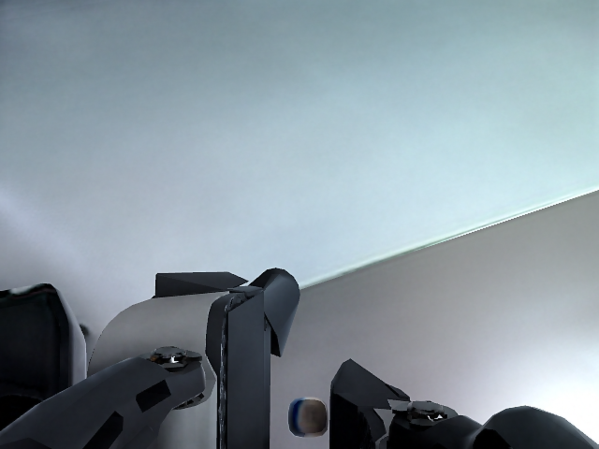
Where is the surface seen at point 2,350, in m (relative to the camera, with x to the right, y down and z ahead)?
(-0.089, 0.038, 0.147)

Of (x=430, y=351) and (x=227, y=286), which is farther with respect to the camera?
(x=430, y=351)

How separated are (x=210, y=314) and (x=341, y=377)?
0.134 ft

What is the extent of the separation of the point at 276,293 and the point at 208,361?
0.084ft

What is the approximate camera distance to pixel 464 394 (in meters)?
0.164

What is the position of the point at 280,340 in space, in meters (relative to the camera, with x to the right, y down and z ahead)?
(-0.004, 0.024, 0.103)

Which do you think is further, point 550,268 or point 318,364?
point 550,268

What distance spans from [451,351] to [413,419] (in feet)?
0.375

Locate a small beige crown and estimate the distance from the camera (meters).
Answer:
(305,416), 0.116 meters

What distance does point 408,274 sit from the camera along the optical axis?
18.6 centimetres

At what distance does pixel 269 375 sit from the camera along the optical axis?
0.098m

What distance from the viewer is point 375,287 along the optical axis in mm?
182

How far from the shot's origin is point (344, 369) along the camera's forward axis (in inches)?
4.44

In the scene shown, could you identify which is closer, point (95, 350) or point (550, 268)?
point (95, 350)

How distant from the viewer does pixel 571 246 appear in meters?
0.195

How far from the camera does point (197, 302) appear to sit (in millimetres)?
83

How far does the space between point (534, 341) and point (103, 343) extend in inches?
5.97

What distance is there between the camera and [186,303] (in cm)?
8.2
